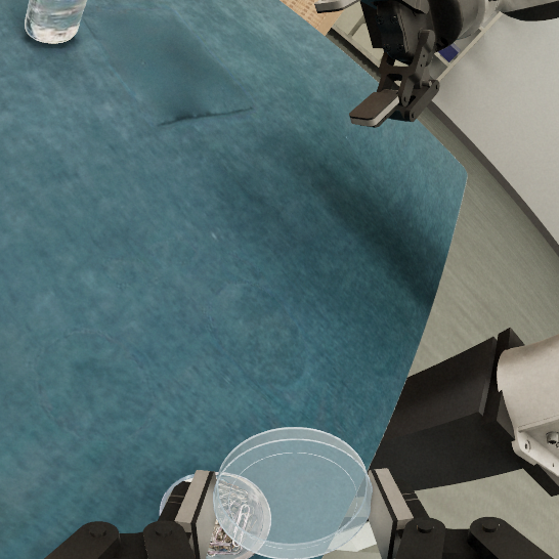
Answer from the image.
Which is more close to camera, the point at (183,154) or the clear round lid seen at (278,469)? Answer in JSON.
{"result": "clear round lid seen at (278,469)"}
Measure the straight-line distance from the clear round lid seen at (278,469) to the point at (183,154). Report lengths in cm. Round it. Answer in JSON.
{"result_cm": 32}
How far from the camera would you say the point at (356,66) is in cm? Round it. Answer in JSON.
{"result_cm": 75}
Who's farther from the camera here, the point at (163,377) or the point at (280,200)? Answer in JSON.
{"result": "point at (280,200)"}
